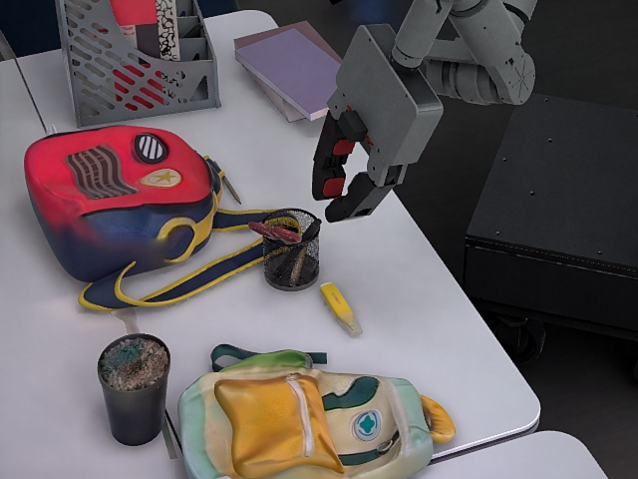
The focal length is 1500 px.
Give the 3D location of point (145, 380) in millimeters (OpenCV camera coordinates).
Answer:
(-234, 190, 2018)

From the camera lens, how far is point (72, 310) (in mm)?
2279

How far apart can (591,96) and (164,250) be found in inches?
76.94

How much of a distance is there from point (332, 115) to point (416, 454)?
505 mm

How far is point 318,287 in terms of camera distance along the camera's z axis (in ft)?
7.59

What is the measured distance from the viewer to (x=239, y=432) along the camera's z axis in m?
2.02

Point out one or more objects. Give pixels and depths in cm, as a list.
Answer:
- dark plant pot [138, 366]: 203.6 cm
- purple book [315, 85]: 263.4 cm
- grey file rack [202, 58]: 270.5 cm
- black mesh pen holder [310, 278]: 230.6 cm

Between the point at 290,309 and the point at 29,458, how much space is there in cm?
46.1

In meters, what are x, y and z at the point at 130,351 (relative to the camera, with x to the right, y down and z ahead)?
(-0.260, 0.154, 2.060)

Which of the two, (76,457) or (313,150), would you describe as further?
(313,150)

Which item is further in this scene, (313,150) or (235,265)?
(313,150)

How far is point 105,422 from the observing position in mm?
2100

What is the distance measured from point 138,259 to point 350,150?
377 millimetres

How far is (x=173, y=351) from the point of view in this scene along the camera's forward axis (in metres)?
2.21

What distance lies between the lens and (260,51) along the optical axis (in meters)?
2.72

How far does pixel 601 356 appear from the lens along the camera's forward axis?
10.534ft

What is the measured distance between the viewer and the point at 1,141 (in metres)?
2.62

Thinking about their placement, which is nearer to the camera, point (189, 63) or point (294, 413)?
point (294, 413)
